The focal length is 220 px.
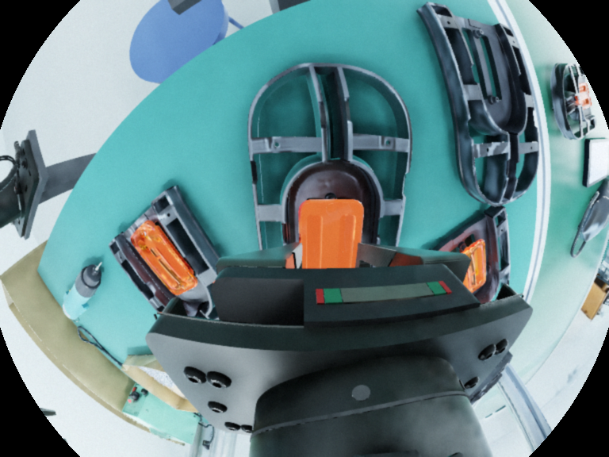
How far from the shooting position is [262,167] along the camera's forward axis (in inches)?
5.74

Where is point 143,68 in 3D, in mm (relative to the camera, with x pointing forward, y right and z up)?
(387, -457, 453)

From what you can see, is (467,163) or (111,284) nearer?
(467,163)

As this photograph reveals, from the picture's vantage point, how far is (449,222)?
0.162 m

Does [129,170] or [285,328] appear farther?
[129,170]

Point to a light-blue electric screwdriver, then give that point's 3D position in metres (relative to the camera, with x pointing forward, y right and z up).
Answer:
(79,290), at (0.162, -0.277, -0.077)

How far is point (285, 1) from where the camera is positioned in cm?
15.1

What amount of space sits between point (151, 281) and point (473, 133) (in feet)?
1.008

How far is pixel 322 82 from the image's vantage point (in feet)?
0.400

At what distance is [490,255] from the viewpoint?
0.527 ft

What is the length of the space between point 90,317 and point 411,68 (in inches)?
21.25

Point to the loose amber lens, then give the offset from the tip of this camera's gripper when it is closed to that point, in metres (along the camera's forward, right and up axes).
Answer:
(177, 269), offset (0.027, -0.124, -0.020)

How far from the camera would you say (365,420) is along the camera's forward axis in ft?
0.080

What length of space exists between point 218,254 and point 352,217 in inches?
4.11

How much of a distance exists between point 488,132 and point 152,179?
266mm

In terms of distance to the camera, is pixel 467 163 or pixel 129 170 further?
pixel 129 170

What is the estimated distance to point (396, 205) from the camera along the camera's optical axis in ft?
0.427

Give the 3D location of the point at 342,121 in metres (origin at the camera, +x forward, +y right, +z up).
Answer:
(0.116, 0.022, 0.061)

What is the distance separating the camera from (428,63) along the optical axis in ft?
0.364
